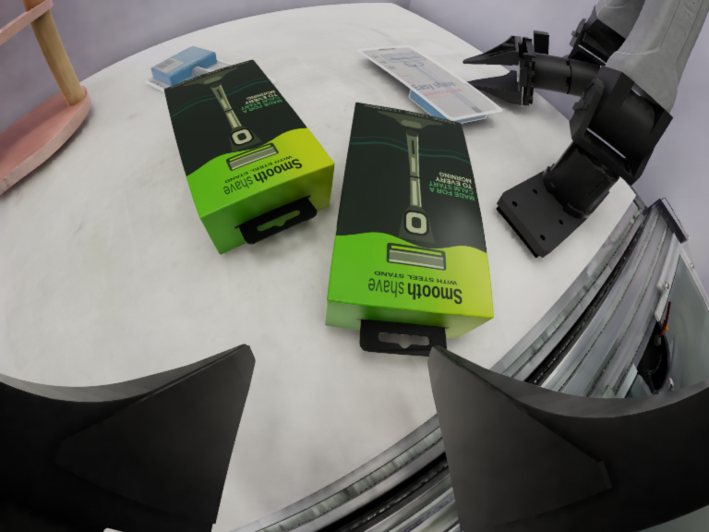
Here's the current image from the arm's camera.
nearest pick (the surface at <138, 403>, the razor pack at <425, 82>):
The surface at <138, 403>.
depth at the pink shelf at <37, 130>:
23.0 centimetres.
the surface at <521, 366> camera range:
22.7 centimetres.
